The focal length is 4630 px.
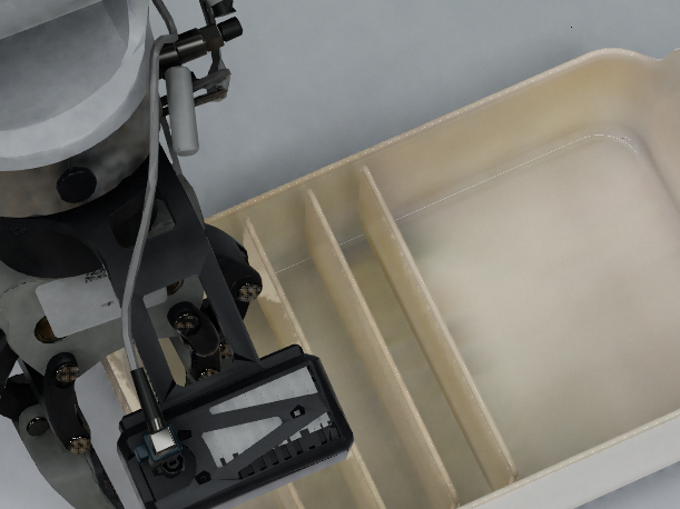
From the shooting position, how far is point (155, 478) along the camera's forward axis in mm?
1417

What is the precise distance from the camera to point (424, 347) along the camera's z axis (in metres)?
1.65

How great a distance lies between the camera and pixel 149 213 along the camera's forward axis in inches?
55.80

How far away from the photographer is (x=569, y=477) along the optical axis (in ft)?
5.17

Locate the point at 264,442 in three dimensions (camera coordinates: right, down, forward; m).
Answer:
(-0.023, 0.058, 1.418)

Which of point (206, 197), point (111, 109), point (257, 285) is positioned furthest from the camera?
point (206, 197)

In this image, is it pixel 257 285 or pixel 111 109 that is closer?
pixel 111 109

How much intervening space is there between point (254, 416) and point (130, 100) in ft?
0.34

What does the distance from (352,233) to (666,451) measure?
14.5 cm

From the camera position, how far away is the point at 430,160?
1654 millimetres

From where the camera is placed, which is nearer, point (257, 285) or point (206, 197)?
point (257, 285)

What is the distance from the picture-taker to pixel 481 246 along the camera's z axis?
1.67 meters

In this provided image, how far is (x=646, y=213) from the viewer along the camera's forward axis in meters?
1.68

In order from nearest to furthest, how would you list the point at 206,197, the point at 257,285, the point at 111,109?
the point at 111,109, the point at 257,285, the point at 206,197

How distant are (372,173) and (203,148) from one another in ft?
0.25

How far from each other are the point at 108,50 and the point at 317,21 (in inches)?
11.14

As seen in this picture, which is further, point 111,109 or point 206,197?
point 206,197

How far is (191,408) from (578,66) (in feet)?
0.93

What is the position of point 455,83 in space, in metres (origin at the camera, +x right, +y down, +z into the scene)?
(0.042, -0.063, 1.694)

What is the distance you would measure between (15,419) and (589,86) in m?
0.26

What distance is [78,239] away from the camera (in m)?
1.44

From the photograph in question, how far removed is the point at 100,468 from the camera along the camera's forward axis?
5.004 feet

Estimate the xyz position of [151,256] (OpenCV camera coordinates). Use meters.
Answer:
(-0.058, 0.001, 1.432)
